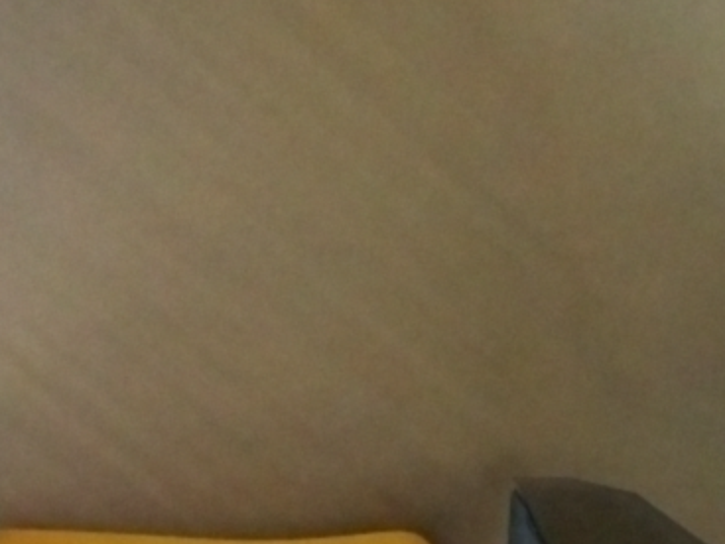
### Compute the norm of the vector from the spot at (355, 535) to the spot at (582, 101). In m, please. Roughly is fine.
0.05

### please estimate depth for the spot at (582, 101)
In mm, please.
146

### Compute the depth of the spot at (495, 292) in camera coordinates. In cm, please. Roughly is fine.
15

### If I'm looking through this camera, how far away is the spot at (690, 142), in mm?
147

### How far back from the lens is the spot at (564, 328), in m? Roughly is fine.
0.15

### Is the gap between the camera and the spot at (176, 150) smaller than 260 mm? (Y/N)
Y.

